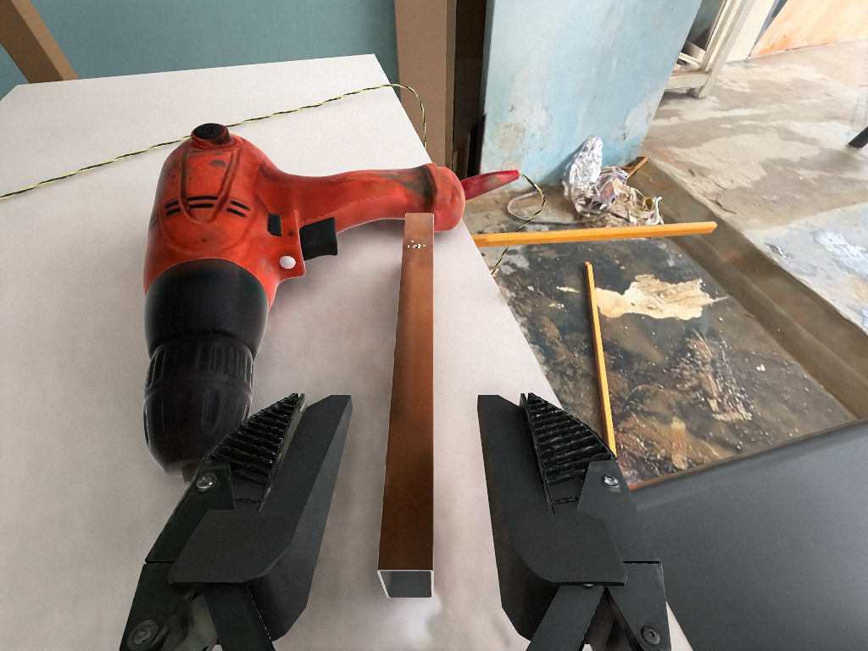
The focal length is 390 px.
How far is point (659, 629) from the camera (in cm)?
8.3
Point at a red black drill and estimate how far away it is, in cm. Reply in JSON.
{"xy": [209, 326], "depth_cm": 17.7}
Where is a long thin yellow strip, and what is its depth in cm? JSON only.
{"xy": [611, 438], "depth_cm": 74.7}
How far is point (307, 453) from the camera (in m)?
0.13
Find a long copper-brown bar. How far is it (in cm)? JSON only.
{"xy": [405, 535], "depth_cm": 13.2}
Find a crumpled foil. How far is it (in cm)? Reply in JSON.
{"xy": [585, 165], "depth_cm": 119.9}
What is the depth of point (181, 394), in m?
0.16
